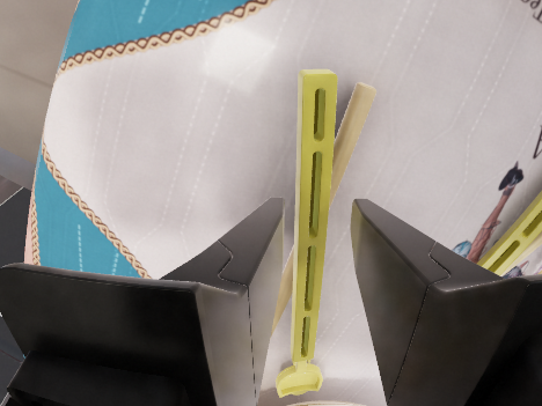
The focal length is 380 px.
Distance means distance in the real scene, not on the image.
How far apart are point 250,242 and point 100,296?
0.041 m

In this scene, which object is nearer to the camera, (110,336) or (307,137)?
(110,336)

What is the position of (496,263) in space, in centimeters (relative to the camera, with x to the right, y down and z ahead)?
(9.0, 2.6, 13.2)

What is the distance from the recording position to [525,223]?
120 mm

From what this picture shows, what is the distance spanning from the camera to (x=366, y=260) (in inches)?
3.53

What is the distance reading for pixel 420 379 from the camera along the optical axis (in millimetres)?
59

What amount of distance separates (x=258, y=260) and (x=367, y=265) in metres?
0.034

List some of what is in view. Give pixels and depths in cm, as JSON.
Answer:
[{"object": "yellow utensil", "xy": [308, 257], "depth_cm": 13.0}]

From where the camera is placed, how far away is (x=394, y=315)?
7.2cm

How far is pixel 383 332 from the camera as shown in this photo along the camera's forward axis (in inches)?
3.07

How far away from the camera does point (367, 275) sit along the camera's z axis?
89 mm

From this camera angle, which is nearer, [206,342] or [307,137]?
[206,342]

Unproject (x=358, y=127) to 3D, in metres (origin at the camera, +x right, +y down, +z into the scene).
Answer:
(0.026, -0.023, 0.110)

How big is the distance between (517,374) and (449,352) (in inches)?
0.51

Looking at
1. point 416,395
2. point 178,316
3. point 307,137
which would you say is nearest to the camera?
point 178,316

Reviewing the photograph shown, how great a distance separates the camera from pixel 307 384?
0.176 metres

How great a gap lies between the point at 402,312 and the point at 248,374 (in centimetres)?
3.1

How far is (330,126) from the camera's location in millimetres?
99
